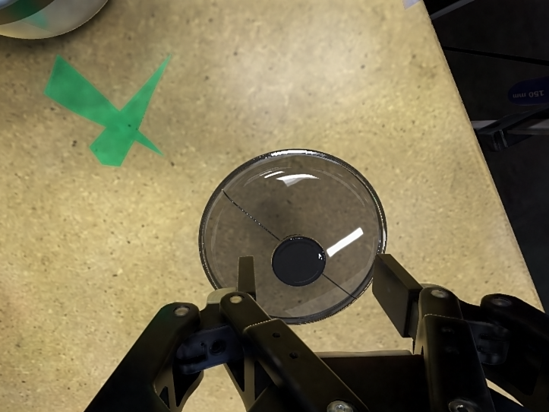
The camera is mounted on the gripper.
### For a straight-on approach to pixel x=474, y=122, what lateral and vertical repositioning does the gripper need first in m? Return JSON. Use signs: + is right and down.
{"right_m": 0.18, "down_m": -0.06}

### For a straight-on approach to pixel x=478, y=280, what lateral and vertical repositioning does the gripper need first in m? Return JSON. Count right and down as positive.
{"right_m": 0.13, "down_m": 0.04}

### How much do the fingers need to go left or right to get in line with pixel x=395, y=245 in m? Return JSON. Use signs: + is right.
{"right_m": 0.07}

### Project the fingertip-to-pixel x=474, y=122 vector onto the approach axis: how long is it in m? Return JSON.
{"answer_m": 0.17}

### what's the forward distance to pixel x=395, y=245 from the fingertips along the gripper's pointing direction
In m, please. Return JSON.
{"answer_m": 0.06}

